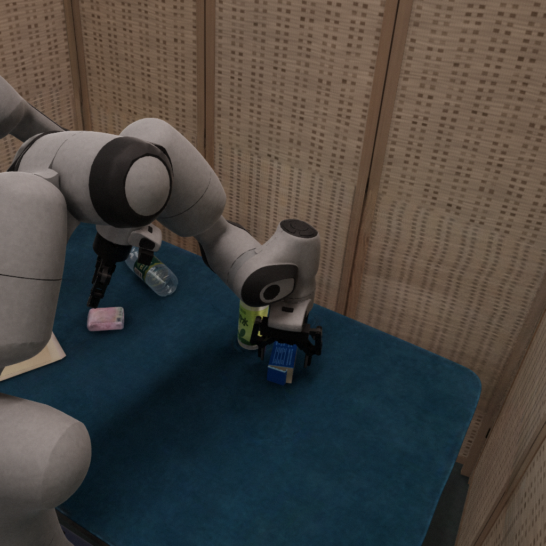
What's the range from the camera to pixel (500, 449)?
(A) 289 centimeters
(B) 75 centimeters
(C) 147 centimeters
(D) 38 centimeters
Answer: C
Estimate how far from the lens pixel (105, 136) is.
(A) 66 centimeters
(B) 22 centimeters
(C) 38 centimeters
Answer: A
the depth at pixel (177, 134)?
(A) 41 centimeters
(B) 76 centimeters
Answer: B
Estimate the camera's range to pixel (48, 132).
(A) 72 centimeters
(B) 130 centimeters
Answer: A
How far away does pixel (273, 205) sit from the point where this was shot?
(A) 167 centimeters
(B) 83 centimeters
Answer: A
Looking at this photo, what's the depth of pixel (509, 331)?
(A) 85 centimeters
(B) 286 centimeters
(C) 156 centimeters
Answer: C
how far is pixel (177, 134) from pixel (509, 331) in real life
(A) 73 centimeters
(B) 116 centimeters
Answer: B
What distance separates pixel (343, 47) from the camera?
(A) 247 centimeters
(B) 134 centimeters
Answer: B
